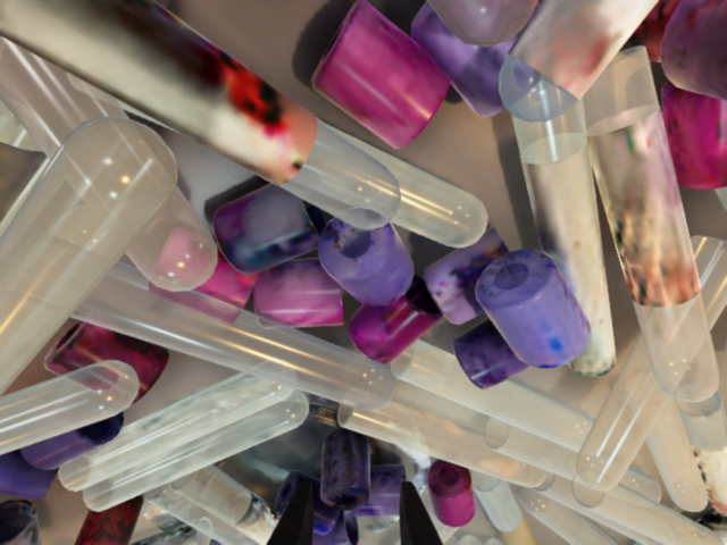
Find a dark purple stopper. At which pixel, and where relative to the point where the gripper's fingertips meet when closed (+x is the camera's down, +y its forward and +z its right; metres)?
(340, 493), offset (0.003, 0.006, -0.005)

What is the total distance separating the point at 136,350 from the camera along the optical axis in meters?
0.096

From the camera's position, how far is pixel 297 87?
77 millimetres

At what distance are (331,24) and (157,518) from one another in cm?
17.4

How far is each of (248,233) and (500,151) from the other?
54mm

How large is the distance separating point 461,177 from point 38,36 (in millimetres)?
72

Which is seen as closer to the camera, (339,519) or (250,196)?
(250,196)

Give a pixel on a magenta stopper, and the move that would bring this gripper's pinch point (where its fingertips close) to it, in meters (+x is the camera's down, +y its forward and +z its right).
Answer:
(399, 72), offset (-0.096, -0.054, 0.008)

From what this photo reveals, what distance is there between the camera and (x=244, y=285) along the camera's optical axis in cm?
8.6

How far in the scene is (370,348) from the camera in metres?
0.096

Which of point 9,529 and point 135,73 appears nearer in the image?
point 135,73

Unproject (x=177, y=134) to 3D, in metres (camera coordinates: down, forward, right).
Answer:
(-0.027, 0.079, -0.036)

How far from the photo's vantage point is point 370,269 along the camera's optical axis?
74 mm

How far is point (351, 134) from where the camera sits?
3.24 inches

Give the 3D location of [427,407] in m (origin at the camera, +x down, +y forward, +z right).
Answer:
(0.044, 0.133, 0.021)

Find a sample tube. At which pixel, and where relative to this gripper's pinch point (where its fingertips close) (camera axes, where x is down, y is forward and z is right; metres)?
[682,315], offset (-0.056, -0.036, 0.066)

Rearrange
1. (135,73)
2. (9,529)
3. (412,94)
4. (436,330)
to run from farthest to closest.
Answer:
(9,529) > (436,330) > (412,94) > (135,73)

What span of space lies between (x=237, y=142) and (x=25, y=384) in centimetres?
10.6

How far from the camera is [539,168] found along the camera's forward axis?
77 millimetres

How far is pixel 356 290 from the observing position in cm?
8.0
